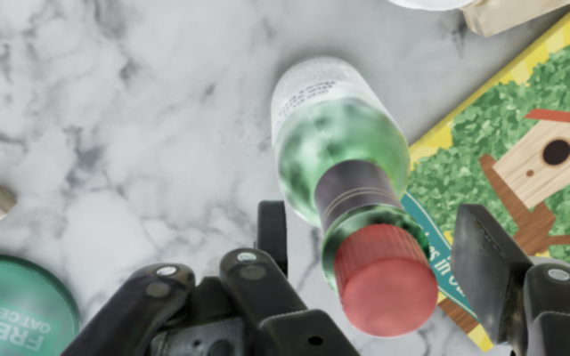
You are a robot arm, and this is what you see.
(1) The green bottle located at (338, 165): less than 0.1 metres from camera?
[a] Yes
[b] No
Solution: [b] No
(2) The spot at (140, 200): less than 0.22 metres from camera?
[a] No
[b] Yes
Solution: [a] No
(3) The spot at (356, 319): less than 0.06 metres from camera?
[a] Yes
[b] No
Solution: [b] No
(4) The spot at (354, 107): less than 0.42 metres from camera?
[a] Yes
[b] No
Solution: [a] Yes
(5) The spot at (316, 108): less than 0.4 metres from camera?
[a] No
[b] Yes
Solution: [b] Yes
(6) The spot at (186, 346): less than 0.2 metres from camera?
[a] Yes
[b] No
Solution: [a] Yes
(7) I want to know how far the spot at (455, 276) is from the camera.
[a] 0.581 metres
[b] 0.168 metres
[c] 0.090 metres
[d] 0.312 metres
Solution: [b] 0.168 metres
